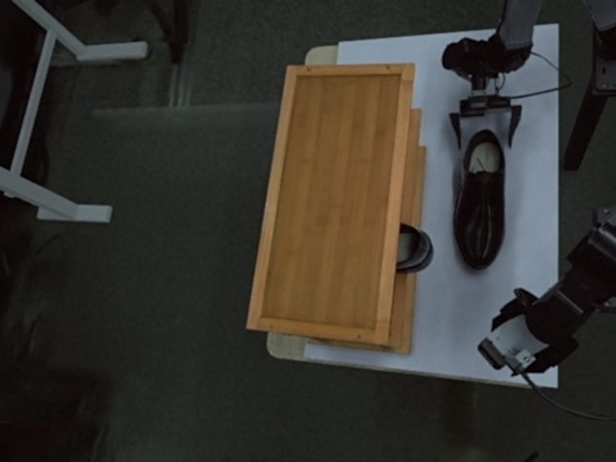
depth at the black leather shoe at (477, 223) = 117.1 cm
camera depth of pixel (419, 66) = 137.0 cm
camera depth of pixel (455, 375) = 115.7 cm
pixel (329, 121) camera range = 96.6 cm
range to pixel (528, 340) = 76.2 cm
pixel (474, 377) depth (from camera) = 114.5 cm
pixel (563, 278) depth value = 74.6 cm
